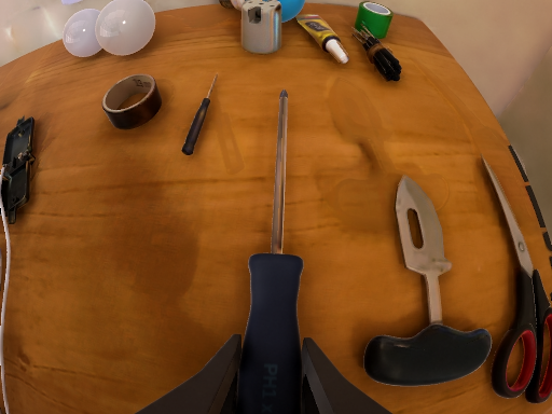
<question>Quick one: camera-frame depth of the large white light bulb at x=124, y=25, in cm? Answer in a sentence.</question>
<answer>The camera is separated from the large white light bulb at x=124, y=25 by 17.0 cm.</answer>
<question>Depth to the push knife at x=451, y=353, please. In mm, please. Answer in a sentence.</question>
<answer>The distance from the camera to the push knife at x=451, y=353 is 100 mm.</answer>
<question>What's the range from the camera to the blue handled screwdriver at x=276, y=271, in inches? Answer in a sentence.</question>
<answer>The distance from the camera to the blue handled screwdriver at x=276, y=271 is 4.0 in.</answer>
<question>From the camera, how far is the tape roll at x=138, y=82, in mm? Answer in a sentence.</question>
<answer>In this image, the depth of the tape roll at x=138, y=82 is roughly 176 mm.</answer>
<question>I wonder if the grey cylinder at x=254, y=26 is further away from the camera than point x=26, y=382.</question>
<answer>yes</answer>
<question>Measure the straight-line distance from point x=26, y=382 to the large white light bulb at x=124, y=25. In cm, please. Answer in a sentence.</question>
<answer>The 3D distance between point x=26, y=382 and the large white light bulb at x=124, y=25 comes to 27.1 cm.</answer>
